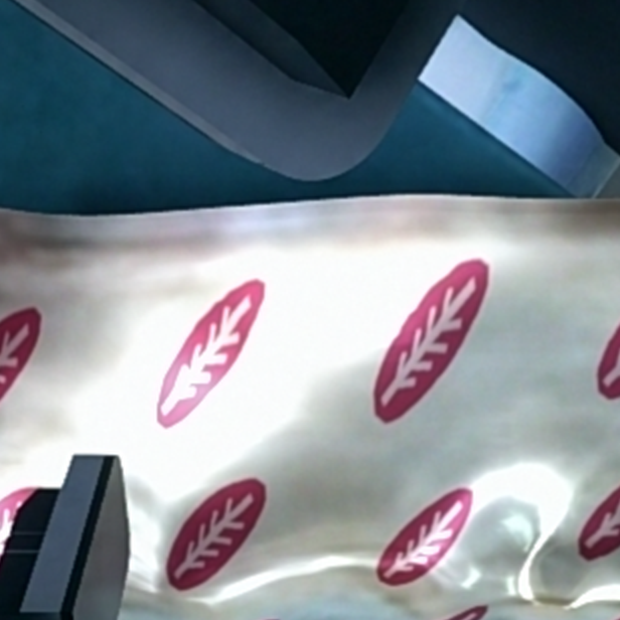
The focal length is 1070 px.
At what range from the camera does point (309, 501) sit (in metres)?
0.18

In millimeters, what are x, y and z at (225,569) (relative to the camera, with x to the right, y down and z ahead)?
(-14, 44, 178)

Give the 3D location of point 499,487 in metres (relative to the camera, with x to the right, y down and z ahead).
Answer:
(0.033, 0.031, 0.184)

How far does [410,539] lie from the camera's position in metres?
0.18

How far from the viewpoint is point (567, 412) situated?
18.5 centimetres

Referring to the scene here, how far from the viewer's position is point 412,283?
18.6 cm

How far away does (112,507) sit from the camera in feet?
0.51

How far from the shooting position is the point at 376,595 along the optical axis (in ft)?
0.61

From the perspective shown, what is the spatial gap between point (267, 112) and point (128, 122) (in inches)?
6.54

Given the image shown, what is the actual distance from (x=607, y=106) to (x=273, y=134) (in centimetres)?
49.6

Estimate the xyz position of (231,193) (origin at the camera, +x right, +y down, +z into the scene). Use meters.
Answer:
(-0.015, -0.023, 0.213)

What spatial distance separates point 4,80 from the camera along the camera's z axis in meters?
0.21

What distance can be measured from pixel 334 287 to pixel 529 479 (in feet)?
0.16

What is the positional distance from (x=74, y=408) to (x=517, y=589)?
8.5 centimetres

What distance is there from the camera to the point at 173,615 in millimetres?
180

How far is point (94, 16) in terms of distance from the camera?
0.05 meters

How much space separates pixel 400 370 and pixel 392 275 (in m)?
0.02
